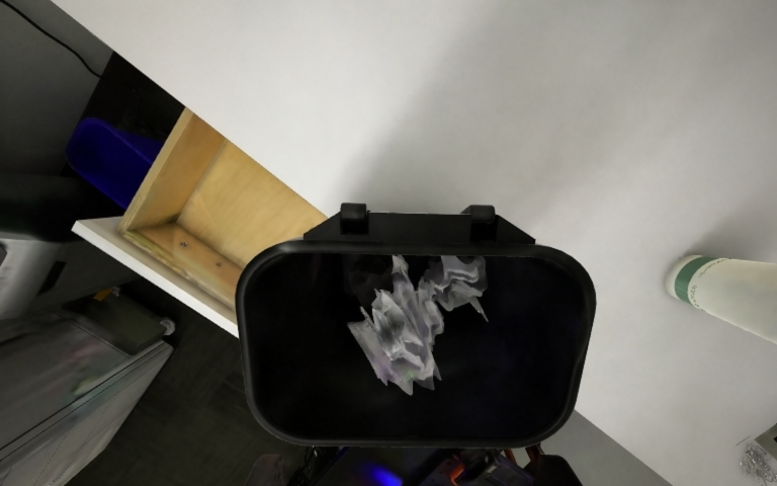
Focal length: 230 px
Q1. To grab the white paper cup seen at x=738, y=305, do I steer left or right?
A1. right

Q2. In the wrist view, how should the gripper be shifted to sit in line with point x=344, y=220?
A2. 30 mm to the left; 81 mm up

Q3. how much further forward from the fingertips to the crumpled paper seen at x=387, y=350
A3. 61 mm

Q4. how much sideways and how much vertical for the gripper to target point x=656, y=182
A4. 306 mm to the right; 108 mm up

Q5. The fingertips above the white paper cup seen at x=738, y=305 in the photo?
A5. no

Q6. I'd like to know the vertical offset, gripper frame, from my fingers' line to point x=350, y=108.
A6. 187 mm up

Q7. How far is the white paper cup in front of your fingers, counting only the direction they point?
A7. 135 mm

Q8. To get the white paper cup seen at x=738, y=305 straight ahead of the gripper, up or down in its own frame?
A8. down

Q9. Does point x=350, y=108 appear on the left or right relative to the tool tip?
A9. left

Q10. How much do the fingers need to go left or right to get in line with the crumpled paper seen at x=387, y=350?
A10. 8 mm to the left

